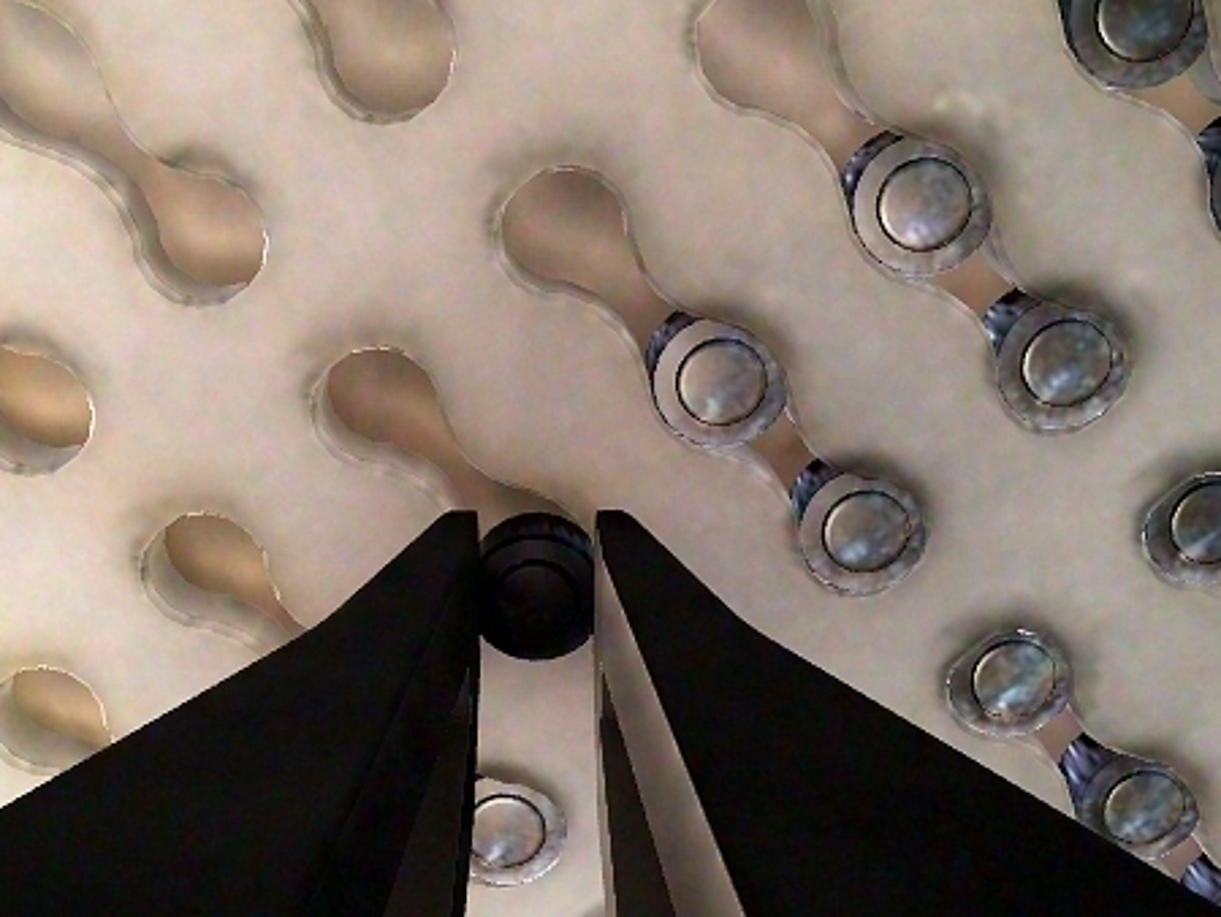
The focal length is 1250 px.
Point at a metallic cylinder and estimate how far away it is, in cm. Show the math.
Pixel: (1075, 375)
Edges: (993, 346), (1117, 389)
Size in pixels = √((1117 − 993)² + (389 − 346)²) = 131 px
Actual size ≈ 1.2 cm
Depth = focal length × actual size / size in pixels = 1250 × 1.2 / 131 = 11.5 cm
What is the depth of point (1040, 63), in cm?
10.1
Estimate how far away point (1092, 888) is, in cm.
4.6
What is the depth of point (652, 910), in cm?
9.0
